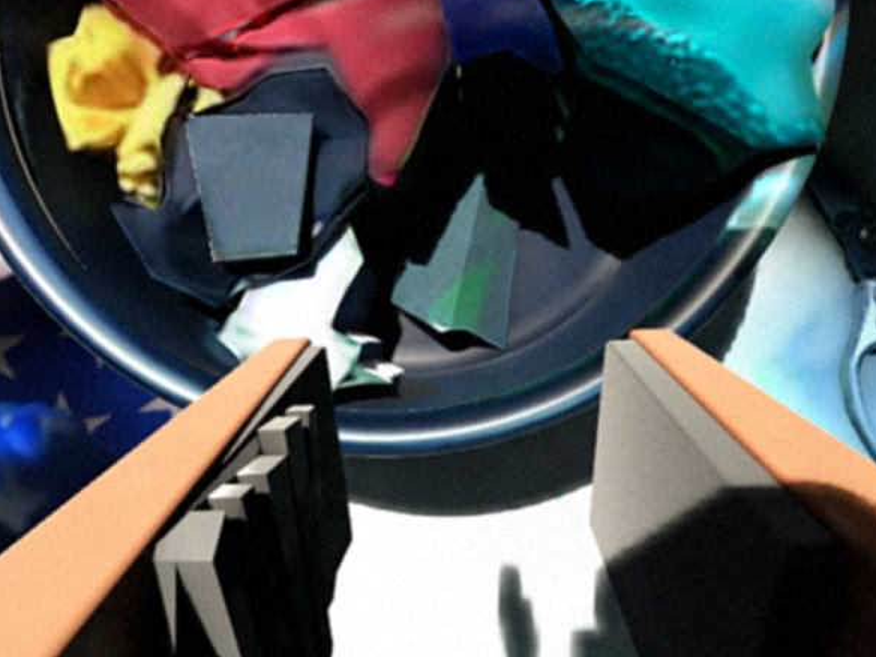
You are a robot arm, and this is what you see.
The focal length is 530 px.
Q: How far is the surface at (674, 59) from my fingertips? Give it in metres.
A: ~0.138 metres.
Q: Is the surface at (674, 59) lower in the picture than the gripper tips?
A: No.
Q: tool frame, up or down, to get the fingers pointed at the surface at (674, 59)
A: Up.
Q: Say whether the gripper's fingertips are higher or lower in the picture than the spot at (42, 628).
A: Higher.
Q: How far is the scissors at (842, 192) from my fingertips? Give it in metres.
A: ~0.251 metres.
